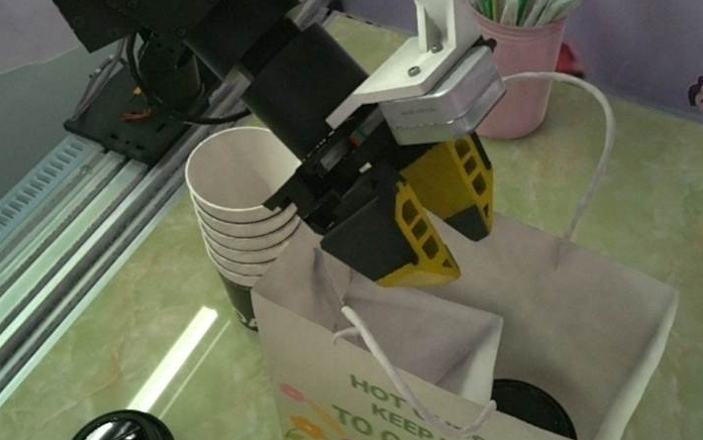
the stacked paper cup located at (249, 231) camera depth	59.2 centimetres.
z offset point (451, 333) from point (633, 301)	8.8 centimetres.
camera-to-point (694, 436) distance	66.8 centimetres.
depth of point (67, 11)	33.0 centimetres.
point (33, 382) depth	69.8 centimetres.
